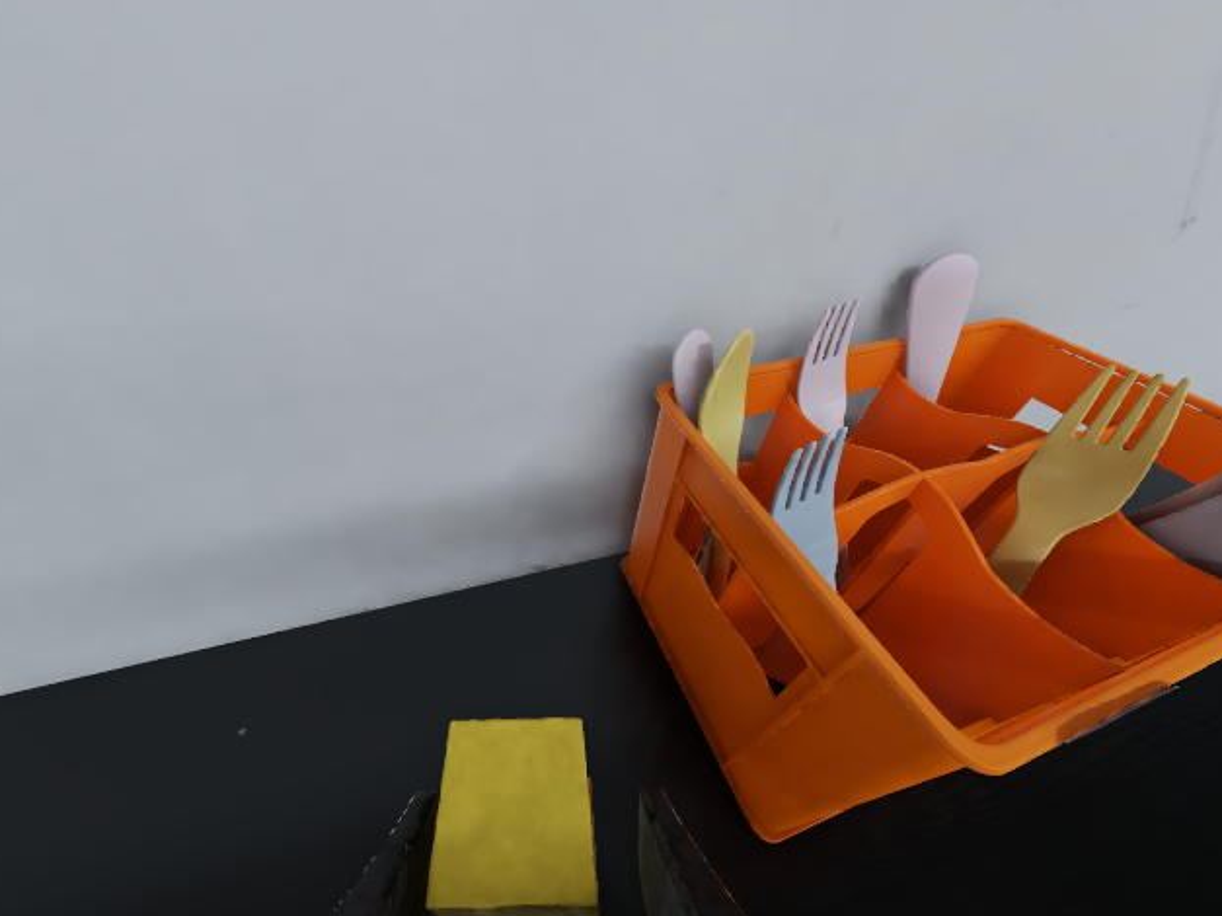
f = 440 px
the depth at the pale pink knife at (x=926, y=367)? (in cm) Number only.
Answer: 20.1
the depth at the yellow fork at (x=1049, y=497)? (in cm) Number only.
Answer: 15.8
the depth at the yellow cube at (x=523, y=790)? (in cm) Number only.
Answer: 10.2
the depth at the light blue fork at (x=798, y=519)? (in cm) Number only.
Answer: 13.6
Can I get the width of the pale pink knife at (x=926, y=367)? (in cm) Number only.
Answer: 2.5
